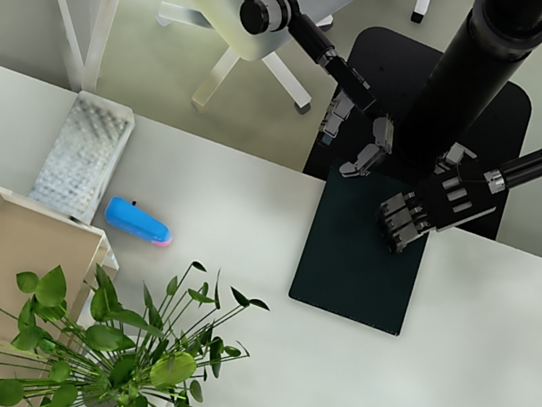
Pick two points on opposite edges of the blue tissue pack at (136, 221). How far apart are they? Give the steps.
Actual span: about 13.6 cm
Edges: (107, 207), (172, 239)
Span in the image = sqrt((172 - 107)^2 + (239 - 207)^2) = 72 px
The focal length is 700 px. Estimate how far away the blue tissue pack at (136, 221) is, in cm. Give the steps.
Depth = focal length * actual span / span in the image = 700 * 13.6 / 72 = 132.2 cm
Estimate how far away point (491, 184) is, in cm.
131.6
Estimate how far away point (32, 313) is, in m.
0.99
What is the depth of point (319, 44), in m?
1.36
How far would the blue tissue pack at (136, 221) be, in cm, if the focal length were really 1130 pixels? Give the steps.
Depth = focal length * actual span / span in the image = 1130 * 13.6 / 72 = 213.4 cm
